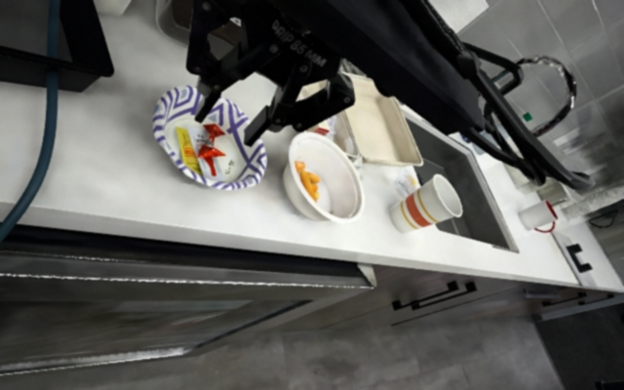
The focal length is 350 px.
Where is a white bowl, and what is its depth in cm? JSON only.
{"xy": [345, 183], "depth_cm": 58.1}
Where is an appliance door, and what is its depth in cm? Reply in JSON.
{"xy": [46, 278], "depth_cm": 32.7}
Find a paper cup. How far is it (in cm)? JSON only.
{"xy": [415, 208], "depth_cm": 65.6}
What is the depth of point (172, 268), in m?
0.41
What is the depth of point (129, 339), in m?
0.70
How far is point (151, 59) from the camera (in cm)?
46.9
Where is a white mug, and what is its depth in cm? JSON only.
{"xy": [544, 216], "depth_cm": 135.0}
